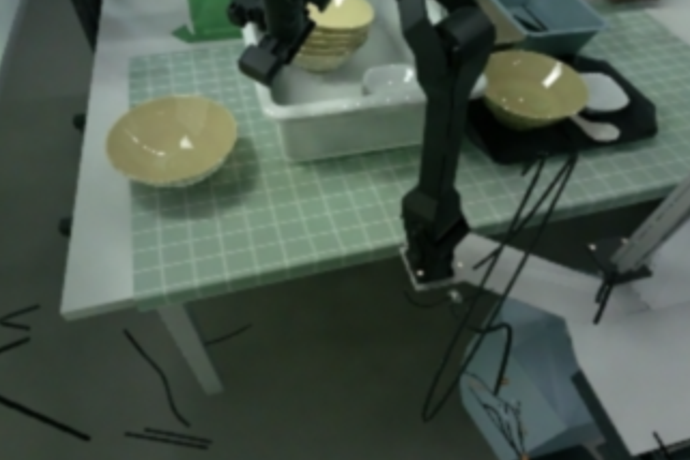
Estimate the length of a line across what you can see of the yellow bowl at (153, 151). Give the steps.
Real span ≈ 21.8 cm
Opposite edges: (105, 140), (235, 140)
Span in pixels = 235 - 105 = 130 px
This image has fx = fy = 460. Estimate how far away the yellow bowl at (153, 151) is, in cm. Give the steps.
Distance from the camera = focal length * real span / span in pixels = 460 * 21.8 / 130 = 77.1 cm
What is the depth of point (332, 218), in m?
0.799
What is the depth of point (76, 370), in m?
1.376
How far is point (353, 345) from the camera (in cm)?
145.0
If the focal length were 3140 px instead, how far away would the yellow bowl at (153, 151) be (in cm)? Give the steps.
Distance from the camera = focal length * real span / span in pixels = 3140 * 21.8 / 130 = 526.6 cm
